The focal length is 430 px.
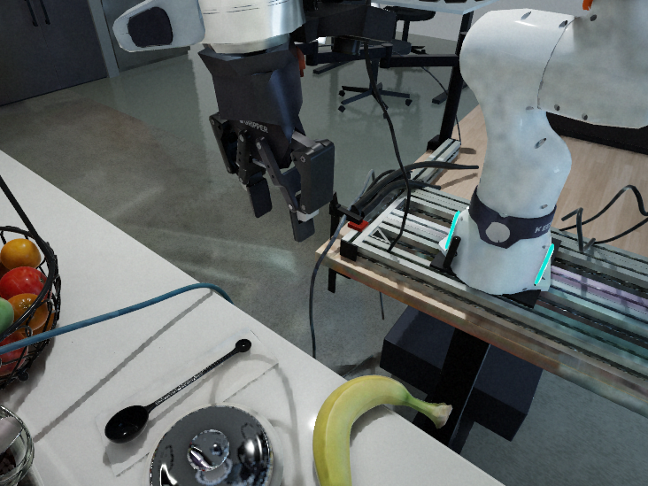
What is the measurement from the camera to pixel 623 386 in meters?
0.625

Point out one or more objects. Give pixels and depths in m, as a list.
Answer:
- yellow banana (364, 389): 0.527 m

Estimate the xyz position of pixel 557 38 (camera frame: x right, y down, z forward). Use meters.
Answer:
(0.265, -0.233, 0.504)

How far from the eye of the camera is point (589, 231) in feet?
2.991

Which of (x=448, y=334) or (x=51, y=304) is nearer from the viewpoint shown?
(x=51, y=304)

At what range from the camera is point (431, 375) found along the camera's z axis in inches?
52.15

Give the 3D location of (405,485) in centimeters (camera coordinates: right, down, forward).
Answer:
(8.7, 26.4, 47.5)

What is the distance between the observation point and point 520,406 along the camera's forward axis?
1.201 m

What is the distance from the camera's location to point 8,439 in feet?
1.254

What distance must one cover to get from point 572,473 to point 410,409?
49.5 cm

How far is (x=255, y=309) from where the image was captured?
1821 mm

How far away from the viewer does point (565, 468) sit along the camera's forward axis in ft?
4.443

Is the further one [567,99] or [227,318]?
[227,318]

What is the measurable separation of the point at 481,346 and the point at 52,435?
842mm

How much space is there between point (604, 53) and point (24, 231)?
31.15 inches

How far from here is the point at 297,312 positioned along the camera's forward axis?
5.961 ft

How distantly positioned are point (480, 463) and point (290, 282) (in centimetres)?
100.2
